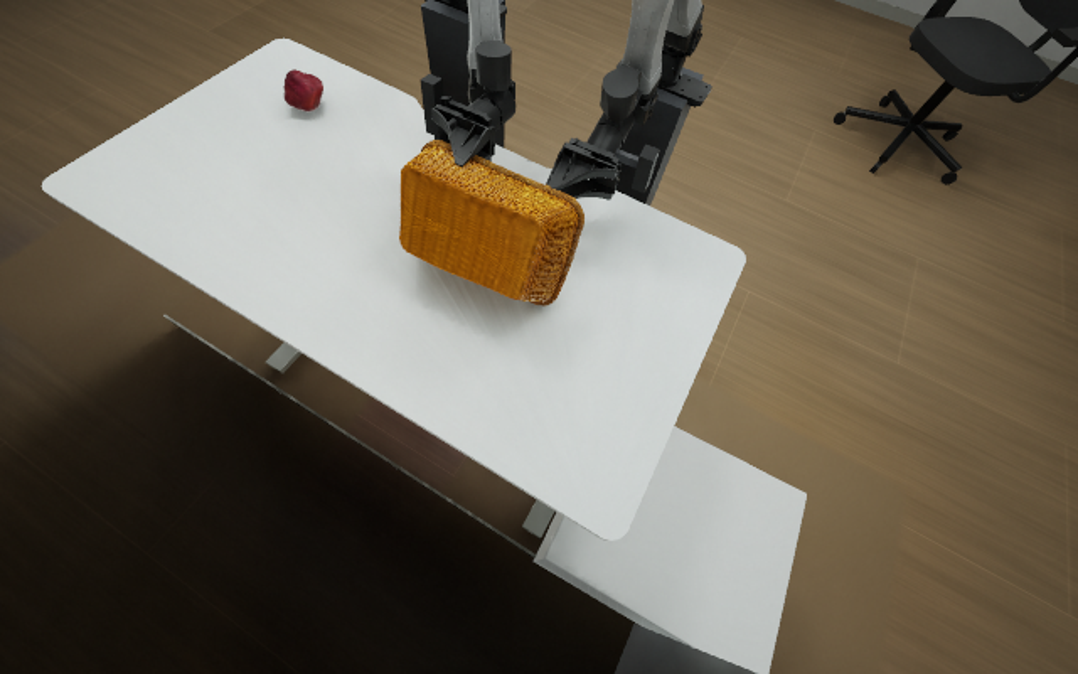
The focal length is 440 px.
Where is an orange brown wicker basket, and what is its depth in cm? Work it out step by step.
Pixel: (480, 223)
Endpoints: (401, 187), (572, 260)
Size in pixels = √((572 - 401)² + (260 - 187)²) = 186 px
Physical size ≈ 27.8 cm
Depth = focal length · physical size / size in pixels = 440 · 27.8 / 186 = 65.8 cm
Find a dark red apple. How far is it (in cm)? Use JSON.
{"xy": [310, 93], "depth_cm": 91.5}
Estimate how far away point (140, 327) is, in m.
1.532
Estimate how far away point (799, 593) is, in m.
1.298
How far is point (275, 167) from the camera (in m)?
0.878
